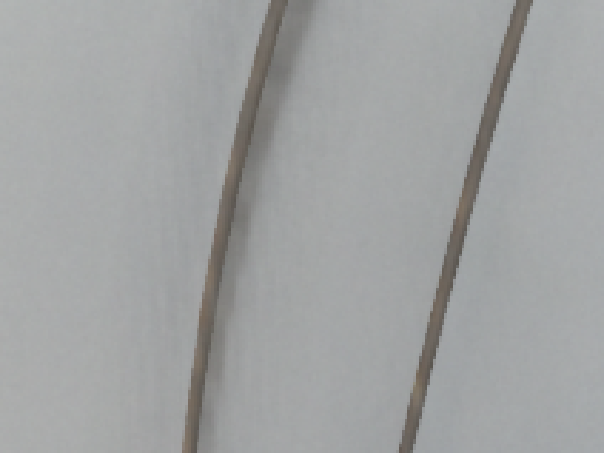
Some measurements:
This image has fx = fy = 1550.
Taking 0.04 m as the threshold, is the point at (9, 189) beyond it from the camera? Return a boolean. True
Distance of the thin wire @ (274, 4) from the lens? The depth is 0.083 m.
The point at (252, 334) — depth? About 0.101 m from the camera.
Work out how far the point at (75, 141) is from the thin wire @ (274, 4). Looks like 0.018 m.
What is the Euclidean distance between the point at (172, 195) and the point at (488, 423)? Roughly 0.027 m in a straight line.
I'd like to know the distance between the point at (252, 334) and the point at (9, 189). My estimate is 0.018 m.
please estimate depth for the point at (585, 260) Maybe 0.100 m.
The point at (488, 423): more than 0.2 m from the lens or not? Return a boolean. False
